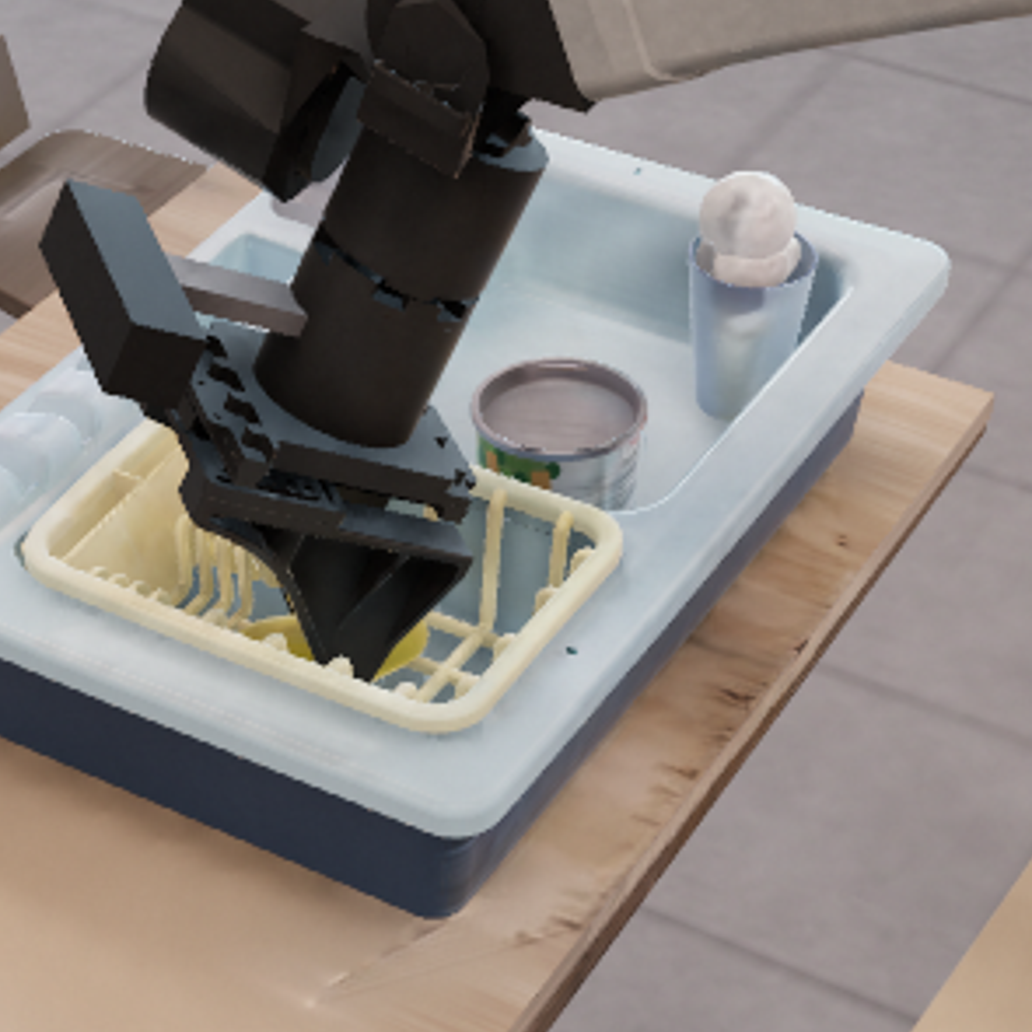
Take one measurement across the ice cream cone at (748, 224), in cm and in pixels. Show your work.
Actual span ~ 4.3 cm
Endpoints: (748, 172), (748, 285)
Span in pixels = 285 - 172 = 113 px
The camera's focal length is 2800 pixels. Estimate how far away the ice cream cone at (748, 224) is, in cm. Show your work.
Depth = focal length * actual span / span in pixels = 2800 * 4.3 / 113 = 106.5 cm
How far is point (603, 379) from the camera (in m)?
1.062
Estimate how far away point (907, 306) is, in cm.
109.7
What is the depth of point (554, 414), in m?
1.052
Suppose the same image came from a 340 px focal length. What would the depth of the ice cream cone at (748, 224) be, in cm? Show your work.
Depth = focal length * actual span / span in pixels = 340 * 4.3 / 113 = 12.9 cm
